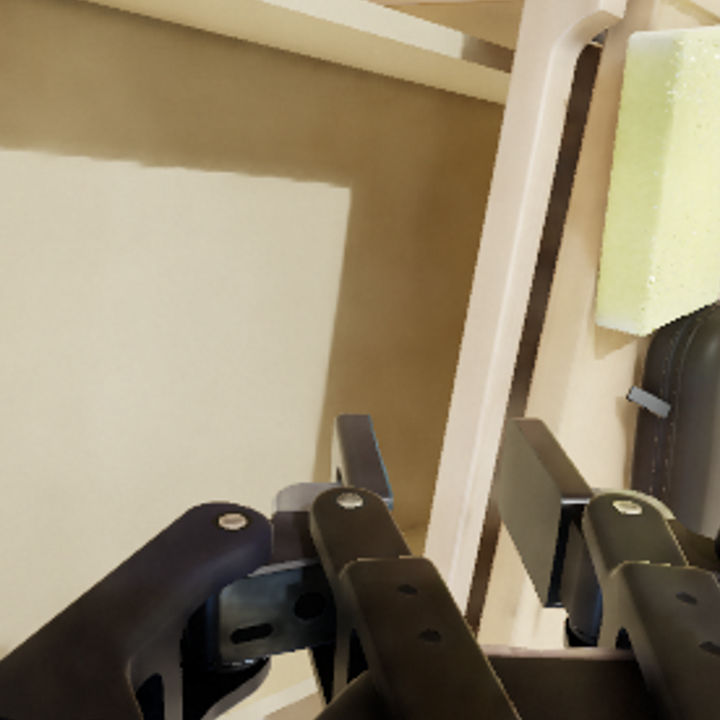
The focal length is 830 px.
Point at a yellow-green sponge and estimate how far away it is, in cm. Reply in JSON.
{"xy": [700, 150], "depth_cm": 31.9}
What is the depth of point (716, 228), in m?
0.347
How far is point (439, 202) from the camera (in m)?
0.546
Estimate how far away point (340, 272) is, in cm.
50.3
